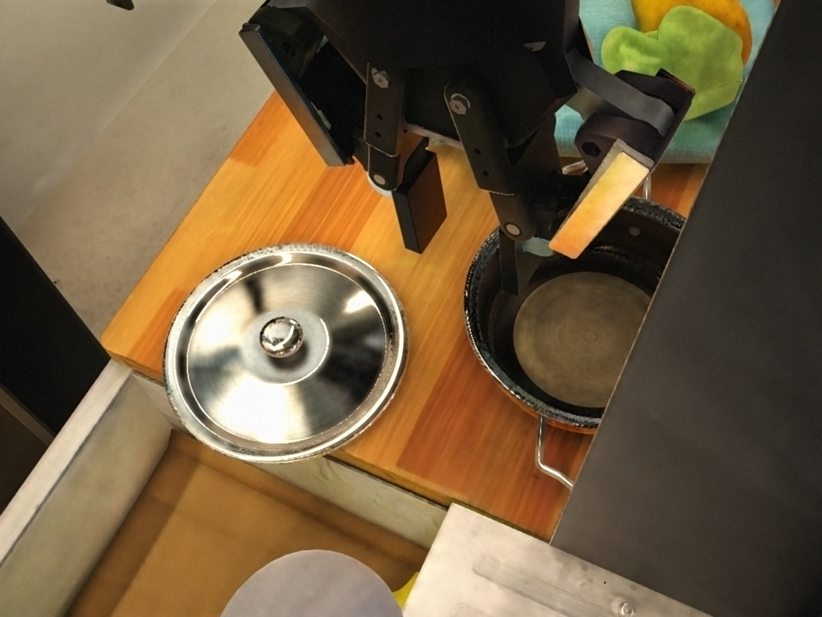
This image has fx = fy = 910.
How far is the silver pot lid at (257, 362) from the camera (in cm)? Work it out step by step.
Actual span ≈ 9.9 cm
Edges: (166, 393), (405, 314)
Span in the image = √((405 - 166)² + (393 - 314)²) = 252 px
Depth = focal length · actual span / span in the image = 910 · 9.9 / 252 = 35.8 cm
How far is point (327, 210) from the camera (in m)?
0.398
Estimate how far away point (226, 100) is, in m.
1.219
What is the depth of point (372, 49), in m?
0.219
